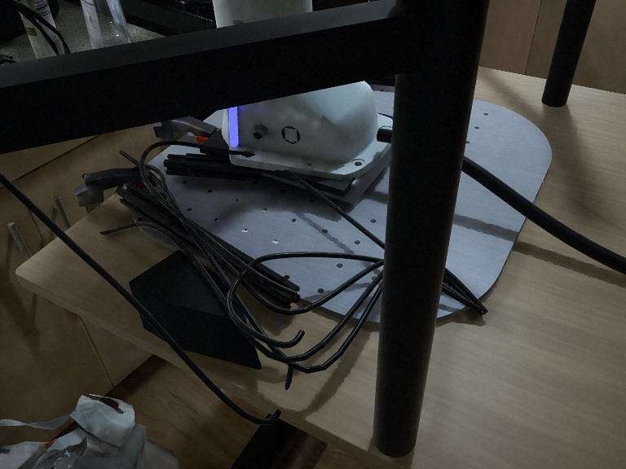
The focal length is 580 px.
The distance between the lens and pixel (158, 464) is 118.8 cm.
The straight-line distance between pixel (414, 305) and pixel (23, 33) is 119.6 cm.
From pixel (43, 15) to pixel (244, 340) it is 86.4 cm.
